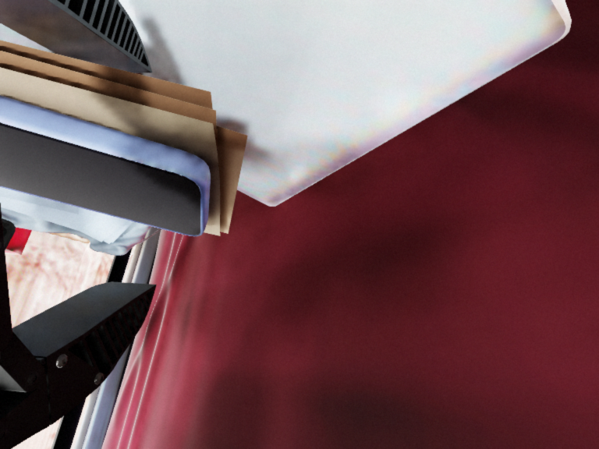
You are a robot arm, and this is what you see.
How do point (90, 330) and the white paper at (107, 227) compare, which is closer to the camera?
Point (90, 330)
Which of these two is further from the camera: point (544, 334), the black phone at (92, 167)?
Point (544, 334)
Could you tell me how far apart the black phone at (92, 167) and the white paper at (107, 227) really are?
66.7 cm
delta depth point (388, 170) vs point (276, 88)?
32.7 cm
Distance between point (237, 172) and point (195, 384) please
66.9 cm
